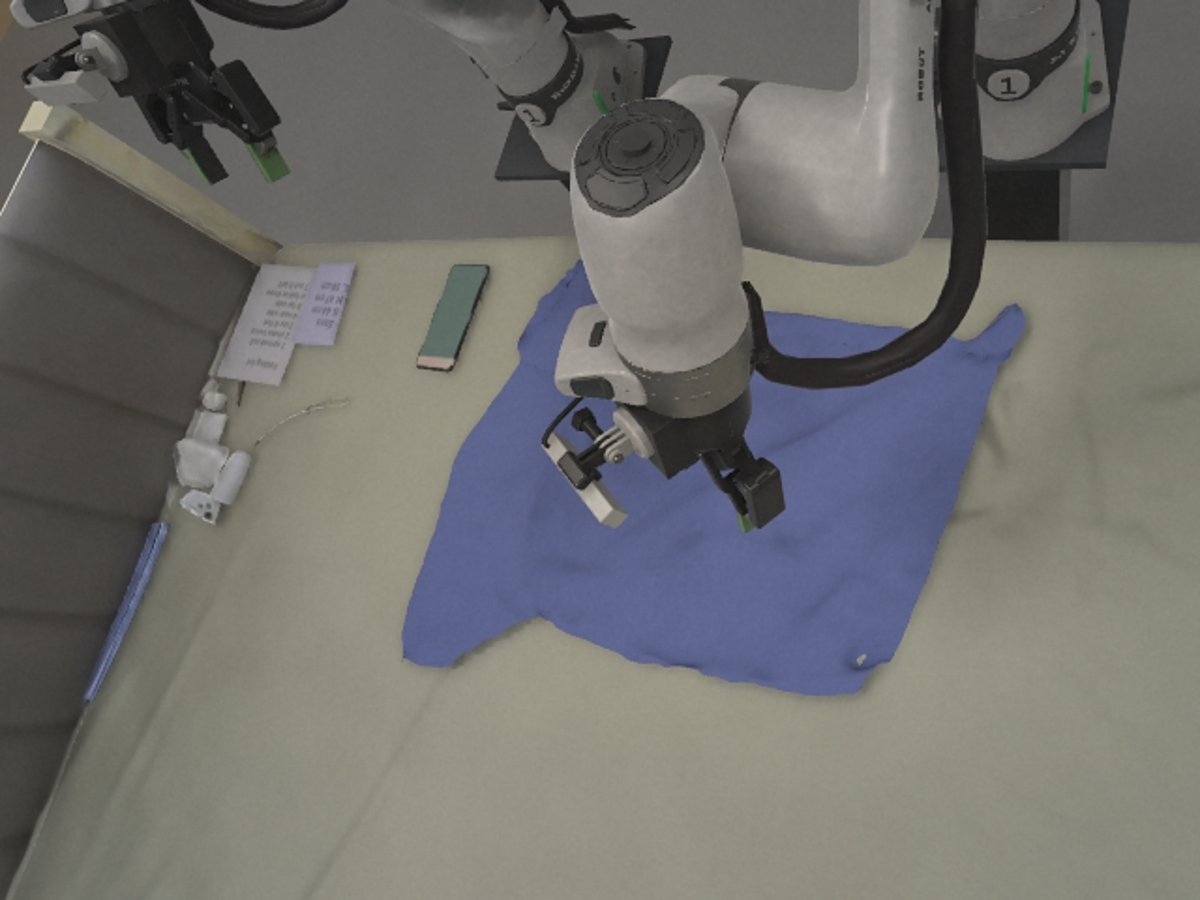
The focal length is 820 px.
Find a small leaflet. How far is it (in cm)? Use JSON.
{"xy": [314, 317], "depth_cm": 133.1}
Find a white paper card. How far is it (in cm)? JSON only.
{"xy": [250, 355], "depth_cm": 135.3}
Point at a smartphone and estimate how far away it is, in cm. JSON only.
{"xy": [465, 299], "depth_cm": 121.4}
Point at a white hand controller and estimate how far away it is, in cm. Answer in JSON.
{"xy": [212, 505], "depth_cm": 126.1}
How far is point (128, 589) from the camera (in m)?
1.292
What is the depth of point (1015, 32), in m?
0.789
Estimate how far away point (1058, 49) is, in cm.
81.5
